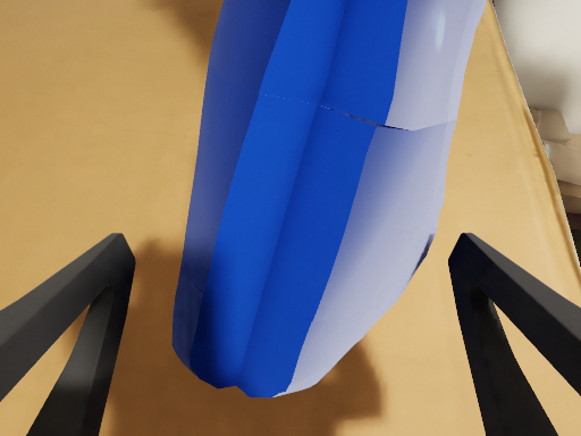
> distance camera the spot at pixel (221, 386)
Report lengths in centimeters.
11.2 centimetres
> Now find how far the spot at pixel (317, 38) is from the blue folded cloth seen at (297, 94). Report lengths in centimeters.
1.1 centimetres
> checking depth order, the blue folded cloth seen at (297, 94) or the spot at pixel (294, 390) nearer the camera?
the blue folded cloth seen at (297, 94)
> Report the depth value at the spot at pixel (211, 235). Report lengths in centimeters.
8.1 centimetres
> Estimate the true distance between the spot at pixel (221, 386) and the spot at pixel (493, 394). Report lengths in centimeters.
7.7 centimetres
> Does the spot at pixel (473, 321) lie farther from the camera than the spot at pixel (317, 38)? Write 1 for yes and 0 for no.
1
